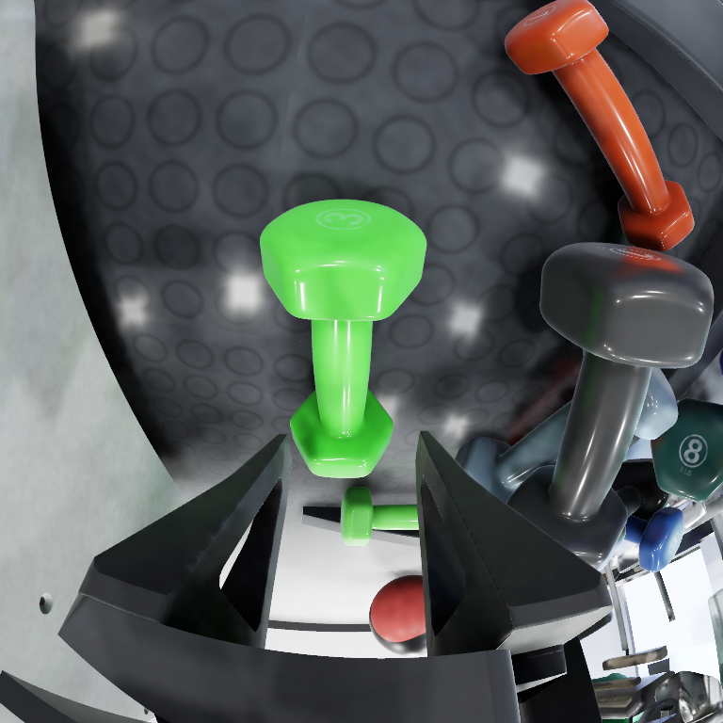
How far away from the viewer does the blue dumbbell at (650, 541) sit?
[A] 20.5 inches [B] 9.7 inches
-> B
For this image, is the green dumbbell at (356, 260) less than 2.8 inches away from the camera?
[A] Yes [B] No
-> B
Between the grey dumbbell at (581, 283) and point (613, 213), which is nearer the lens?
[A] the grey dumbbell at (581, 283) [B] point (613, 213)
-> A
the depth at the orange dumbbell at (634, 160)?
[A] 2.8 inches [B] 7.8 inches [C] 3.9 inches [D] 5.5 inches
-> C
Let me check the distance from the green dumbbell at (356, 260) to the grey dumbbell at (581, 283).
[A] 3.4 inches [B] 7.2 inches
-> A
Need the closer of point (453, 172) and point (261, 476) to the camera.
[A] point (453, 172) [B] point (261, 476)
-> B
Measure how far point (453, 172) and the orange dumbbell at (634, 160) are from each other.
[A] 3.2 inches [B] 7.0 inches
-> A
